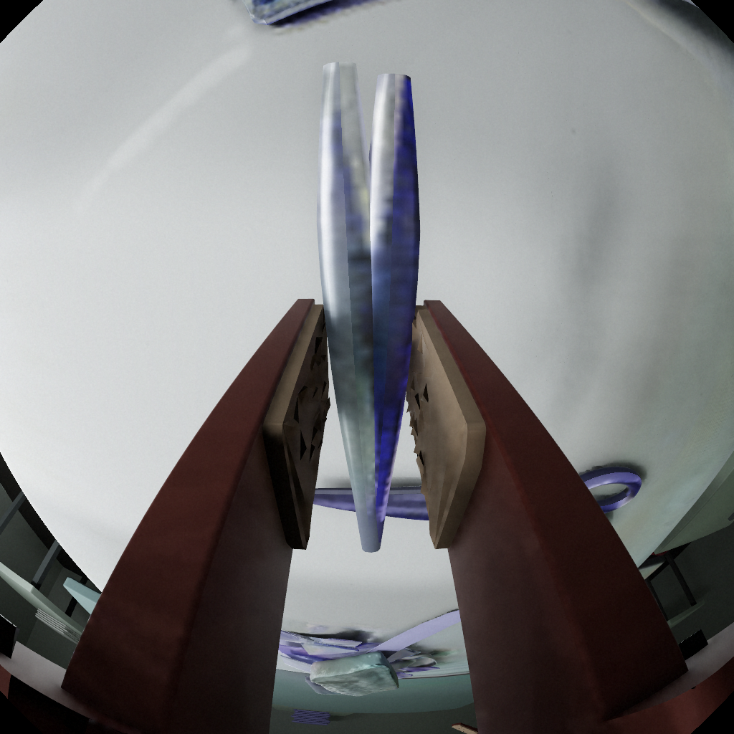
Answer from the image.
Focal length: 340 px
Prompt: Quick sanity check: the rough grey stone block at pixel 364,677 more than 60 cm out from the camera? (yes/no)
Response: no

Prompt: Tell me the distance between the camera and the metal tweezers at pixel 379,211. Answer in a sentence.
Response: From the viewpoint of this photo, the metal tweezers at pixel 379,211 are 5.2 cm away.

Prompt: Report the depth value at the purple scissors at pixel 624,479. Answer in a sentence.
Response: The purple scissors at pixel 624,479 appear at a camera distance of 17.0 cm.

